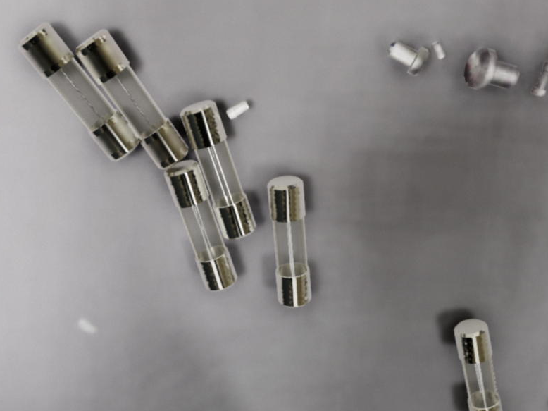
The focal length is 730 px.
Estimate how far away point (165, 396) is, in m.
0.125
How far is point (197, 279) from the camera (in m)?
0.115
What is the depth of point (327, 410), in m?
0.126
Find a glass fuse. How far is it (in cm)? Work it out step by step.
Pixel: (132, 92)
Edge pixels: (88, 38), (176, 163)
Apparent span = sqrt((176 - 88)^2 + (163 - 38)^2) = 153 px
True span: about 2.0 cm
Depth = focal length * true span / apparent span = 730 * 2.0 / 153 = 9.5 cm
